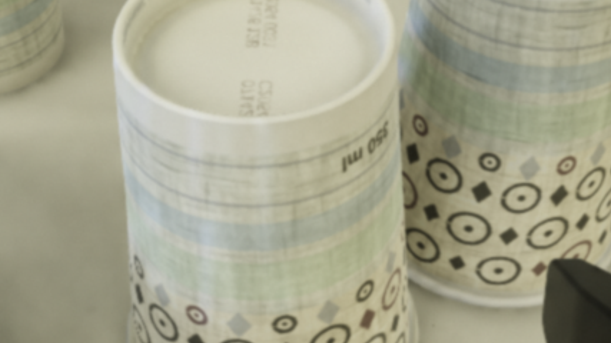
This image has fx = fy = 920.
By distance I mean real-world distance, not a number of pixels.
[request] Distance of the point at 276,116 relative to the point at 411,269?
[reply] ~12.7cm
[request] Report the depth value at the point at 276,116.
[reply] ~17.5cm
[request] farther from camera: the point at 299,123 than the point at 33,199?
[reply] no
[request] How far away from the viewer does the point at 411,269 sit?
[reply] ~28.8cm
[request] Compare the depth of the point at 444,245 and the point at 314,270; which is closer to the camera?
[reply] the point at 314,270
